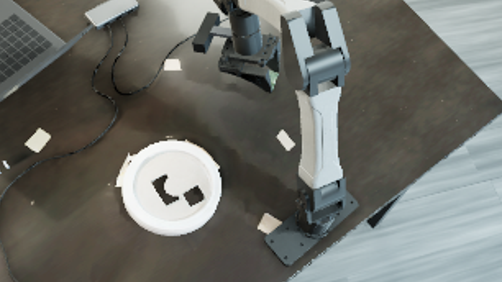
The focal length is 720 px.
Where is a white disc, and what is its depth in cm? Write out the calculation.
Position in the image: (173, 220)
Opposite edges: (123, 188), (221, 188)
Span in pixels = 221 - 123 = 98 px
Real span ~ 18.0 cm
Distance = focal length * real span / span in pixels = 720 * 18.0 / 98 = 132.2 cm
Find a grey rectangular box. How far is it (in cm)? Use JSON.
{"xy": [100, 18], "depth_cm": 150.8}
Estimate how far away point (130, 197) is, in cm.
130.5
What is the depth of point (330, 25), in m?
1.141
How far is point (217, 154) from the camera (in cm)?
141.8
